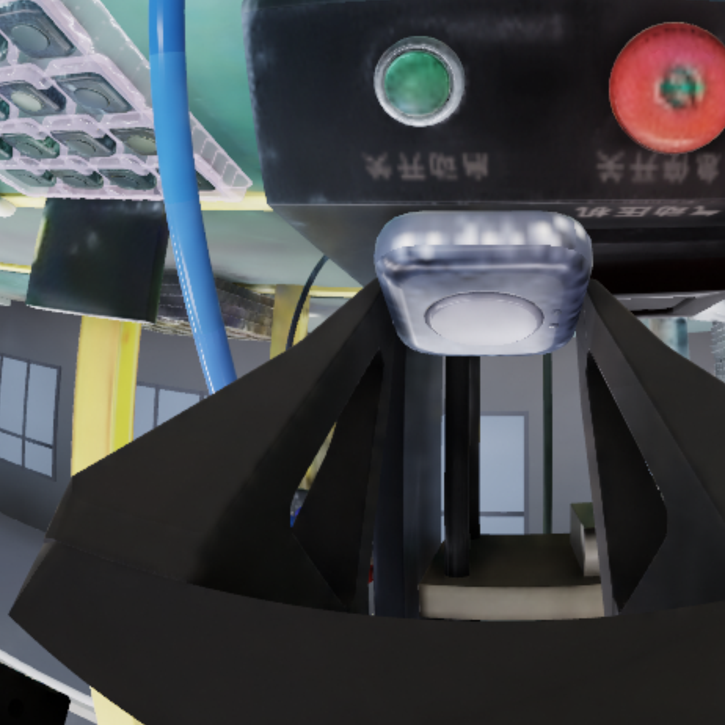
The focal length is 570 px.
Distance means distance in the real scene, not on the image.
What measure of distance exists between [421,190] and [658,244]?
9.5 cm

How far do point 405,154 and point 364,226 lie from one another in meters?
0.046

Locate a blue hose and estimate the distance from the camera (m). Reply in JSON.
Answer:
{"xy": [167, 102], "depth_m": 0.122}

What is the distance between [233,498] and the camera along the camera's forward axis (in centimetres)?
5.4

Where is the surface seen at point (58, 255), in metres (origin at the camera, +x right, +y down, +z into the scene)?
(-0.277, -0.074, 0.462)

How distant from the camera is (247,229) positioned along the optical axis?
59.1 centimetres

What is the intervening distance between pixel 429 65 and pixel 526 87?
31 millimetres

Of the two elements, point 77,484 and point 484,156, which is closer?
point 77,484

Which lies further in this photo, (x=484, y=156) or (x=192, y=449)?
(x=484, y=156)

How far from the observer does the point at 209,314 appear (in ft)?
0.497

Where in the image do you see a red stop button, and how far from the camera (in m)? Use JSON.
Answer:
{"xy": [669, 74], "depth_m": 0.123}

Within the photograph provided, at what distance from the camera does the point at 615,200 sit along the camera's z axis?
0.168 metres

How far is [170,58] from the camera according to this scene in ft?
0.384

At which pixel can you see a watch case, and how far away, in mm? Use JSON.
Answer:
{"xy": [531, 308], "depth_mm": 99}

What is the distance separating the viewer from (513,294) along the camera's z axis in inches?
3.79

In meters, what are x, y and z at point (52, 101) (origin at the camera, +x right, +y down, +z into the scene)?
(-0.196, -0.135, 0.285)

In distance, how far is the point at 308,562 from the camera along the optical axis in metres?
0.074

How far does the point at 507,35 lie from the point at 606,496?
13.1cm

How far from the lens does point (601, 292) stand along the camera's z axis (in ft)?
0.312
